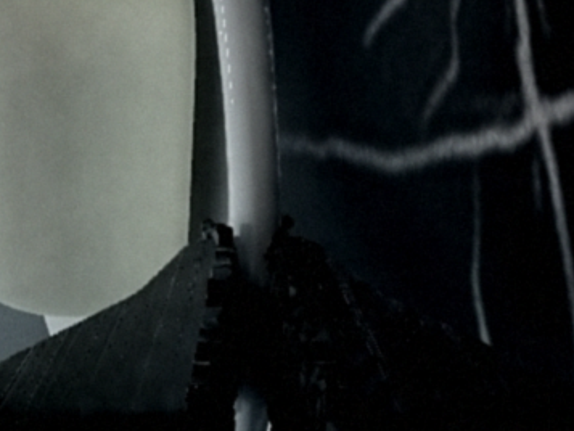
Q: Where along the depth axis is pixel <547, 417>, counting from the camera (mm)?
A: It's about 125 millimeters away.
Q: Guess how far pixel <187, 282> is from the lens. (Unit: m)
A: Close to 0.168 meters.
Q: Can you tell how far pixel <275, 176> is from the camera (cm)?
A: Pixel <275, 176> sits about 18.5 centimeters away.
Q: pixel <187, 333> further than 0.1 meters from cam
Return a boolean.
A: true
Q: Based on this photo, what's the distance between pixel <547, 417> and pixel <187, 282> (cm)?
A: 5.2 centimeters or so.
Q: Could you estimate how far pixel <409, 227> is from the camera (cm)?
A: It's about 25.2 centimeters away.
